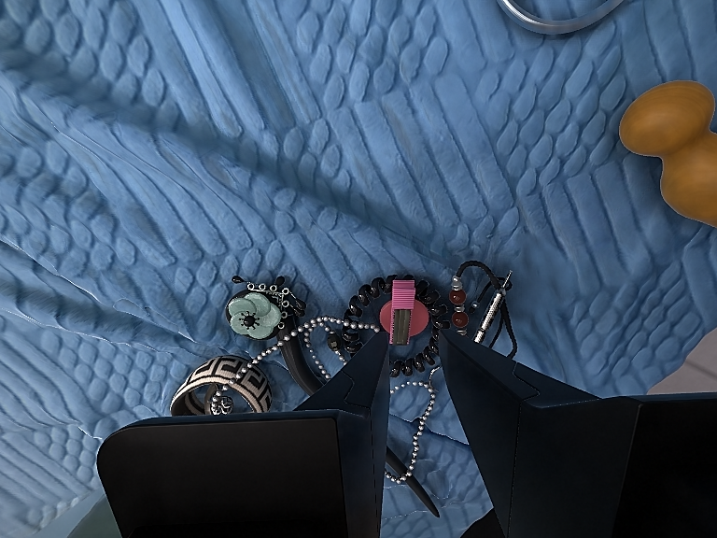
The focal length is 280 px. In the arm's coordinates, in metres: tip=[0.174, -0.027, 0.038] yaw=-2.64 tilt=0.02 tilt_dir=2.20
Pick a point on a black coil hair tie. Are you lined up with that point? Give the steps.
Black coil hair tie: at (409, 364)
Spot straight below the gripper: (405, 315)
Offset right in the picture ≈ 0.002 m
Offset up in the picture ≈ -0.029 m
Picture right, in the arm's axes = (cos(yaw), sin(yaw)) = (cos(-2.64), sin(-2.64)) = (-0.877, -0.481)
Picture up, in the arm's axes = (-sin(yaw), cos(yaw)) = (0.481, -0.877)
Move = offset right × picture right + offset up × picture up = 0.002 × (-0.877, -0.481) + (-0.029) × (0.481, -0.877) = (-0.016, 0.024) m
Goal = tip + move = (0.174, -0.027) + (-0.016, 0.024) = (0.158, -0.003) m
Length of the move = √((-0.016)² + 0.024²) = 0.029 m
Lined up (within 0.02 m)? 0.029 ≥ 0.02, so no
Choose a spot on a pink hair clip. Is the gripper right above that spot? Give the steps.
Pink hair clip: at (401, 320)
Spot straight below the gripper: (405, 315)
Offset right in the picture ≈ -0.002 m
Offset up in the picture ≈ -0.005 m
Picture right, in the arm's axes = (cos(yaw), sin(yaw)) = (cos(-2.64), sin(-2.64)) = (-0.877, -0.481)
Picture up, in the arm's axes = (-sin(yaw), cos(yaw)) = (0.481, -0.877)
Move = offset right × picture right + offset up × picture up = -0.002 × (-0.877, -0.481) + (-0.005) × (0.481, -0.877) = (-0.001, 0.005) m
Goal = tip + move = (0.174, -0.027) + (-0.001, 0.005) = (0.173, -0.022) m
Length of the move = √((-0.001)² + 0.005²) = 0.005 m
Lined up (within 0.02 m)? 0.005 < 0.02, so yes
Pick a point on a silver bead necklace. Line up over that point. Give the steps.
Silver bead necklace: at (336, 342)
Spot straight below the gripper: (405, 315)
Offset right in the picture ≈ -0.034 m
Offset up in the picture ≈ -0.016 m
Picture right, in the arm's axes = (cos(yaw), sin(yaw)) = (cos(-2.64), sin(-2.64)) = (-0.877, -0.481)
Picture up, in the arm's axes = (-sin(yaw), cos(yaw)) = (0.481, -0.877)
Move = offset right × picture right + offset up × picture up = -0.034 × (-0.877, -0.481) + (-0.016) × (0.481, -0.877) = (0.022, 0.030) m
Goal = tip + move = (0.174, -0.027) + (0.022, 0.030) = (0.196, 0.003) m
Length of the move = √(0.022² + 0.030²) = 0.037 m
Already lined up (within 0.02 m)? 0.037 ≥ 0.02, so no
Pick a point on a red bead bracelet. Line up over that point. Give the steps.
Red bead bracelet: at (455, 298)
Spot straight below the gripper: (405, 315)
Offset right in the picture ≈ 0.024 m
Offset up in the picture ≈ 0.006 m
Picture right, in the arm's axes = (cos(yaw), sin(yaw)) = (cos(-2.64), sin(-2.64)) = (-0.877, -0.481)
Picture up, in the arm's axes = (-sin(yaw), cos(yaw)) = (0.481, -0.877)
Move = offset right × picture right + offset up × picture up = 0.024 × (-0.877, -0.481) + 0.006 × (0.481, -0.877) = (-0.018, -0.017) m
Goal = tip + move = (0.174, -0.027) + (-0.018, -0.017) = (0.156, -0.044) m
Length of the move = √((-0.018)² + (-0.017)²) = 0.025 m
Already lined up (within 0.02 m)? 0.025 ≥ 0.02, so no
